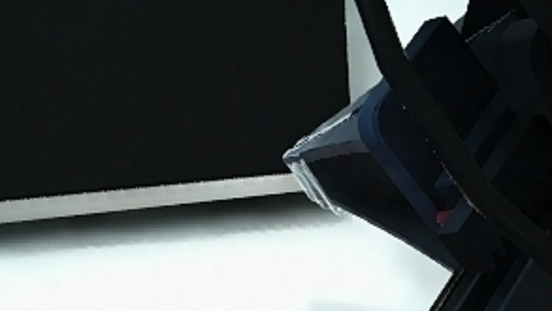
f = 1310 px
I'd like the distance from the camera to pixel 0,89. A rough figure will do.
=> ~15 inches
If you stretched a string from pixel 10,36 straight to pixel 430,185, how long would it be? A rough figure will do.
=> ~8 inches
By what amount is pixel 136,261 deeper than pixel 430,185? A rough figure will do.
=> ~5 inches
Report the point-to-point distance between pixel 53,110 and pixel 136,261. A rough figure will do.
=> ~2 inches
